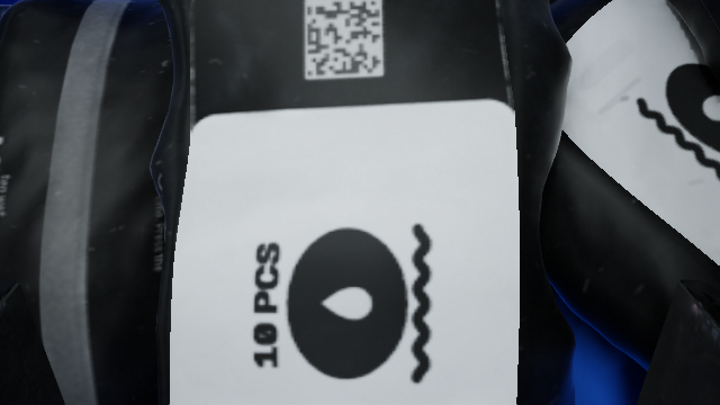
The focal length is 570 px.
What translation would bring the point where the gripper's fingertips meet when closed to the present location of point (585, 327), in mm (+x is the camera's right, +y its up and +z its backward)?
(54, -18, -25)

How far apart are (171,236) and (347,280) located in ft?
0.100

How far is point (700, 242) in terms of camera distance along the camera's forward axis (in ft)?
0.322

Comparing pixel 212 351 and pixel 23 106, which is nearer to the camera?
pixel 212 351

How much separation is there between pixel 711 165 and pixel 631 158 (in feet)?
0.045

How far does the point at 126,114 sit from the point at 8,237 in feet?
0.111

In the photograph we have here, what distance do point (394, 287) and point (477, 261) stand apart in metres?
0.014

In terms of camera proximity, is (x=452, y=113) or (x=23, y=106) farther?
(x=23, y=106)

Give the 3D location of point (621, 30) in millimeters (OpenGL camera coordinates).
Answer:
(53, 35, -116)

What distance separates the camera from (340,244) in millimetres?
91

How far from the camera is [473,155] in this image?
0.091 metres

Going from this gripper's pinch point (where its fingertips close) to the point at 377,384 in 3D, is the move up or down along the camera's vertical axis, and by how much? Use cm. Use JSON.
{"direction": "down", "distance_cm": 1.7}

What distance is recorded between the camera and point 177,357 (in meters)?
0.091

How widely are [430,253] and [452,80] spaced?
2.9cm

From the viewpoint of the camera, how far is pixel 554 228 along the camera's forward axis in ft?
0.359

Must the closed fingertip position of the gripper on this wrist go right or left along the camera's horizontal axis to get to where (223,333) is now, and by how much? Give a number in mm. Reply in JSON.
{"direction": "left", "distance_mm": 20}

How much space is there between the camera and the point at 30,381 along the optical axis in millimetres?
85

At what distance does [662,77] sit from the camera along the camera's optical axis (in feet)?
0.364

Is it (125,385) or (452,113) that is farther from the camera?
(125,385)

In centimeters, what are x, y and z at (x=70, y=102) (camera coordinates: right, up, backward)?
(-6.1, 2.1, -12.0)

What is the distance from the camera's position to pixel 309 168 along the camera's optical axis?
3.69 inches

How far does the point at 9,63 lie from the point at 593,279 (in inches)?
5.02

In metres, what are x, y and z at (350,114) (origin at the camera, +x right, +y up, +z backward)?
(-0.002, 0.015, -0.094)

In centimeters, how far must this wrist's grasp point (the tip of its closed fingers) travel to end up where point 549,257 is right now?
3.9

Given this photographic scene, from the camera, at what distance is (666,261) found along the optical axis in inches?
3.93
